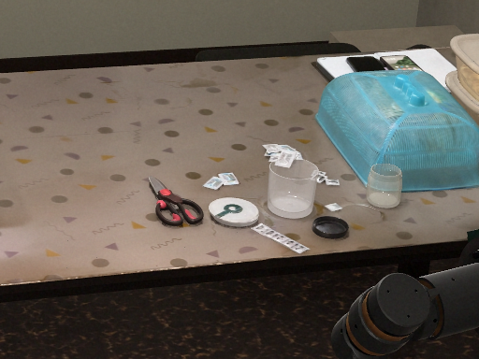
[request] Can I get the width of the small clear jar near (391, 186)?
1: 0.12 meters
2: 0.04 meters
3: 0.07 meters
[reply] 3
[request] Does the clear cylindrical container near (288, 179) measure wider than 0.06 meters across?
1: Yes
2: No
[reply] 1
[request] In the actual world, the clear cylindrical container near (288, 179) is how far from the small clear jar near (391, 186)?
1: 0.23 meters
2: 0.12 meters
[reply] 1
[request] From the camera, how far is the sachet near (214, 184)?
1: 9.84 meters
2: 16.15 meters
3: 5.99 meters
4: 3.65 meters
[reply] 4
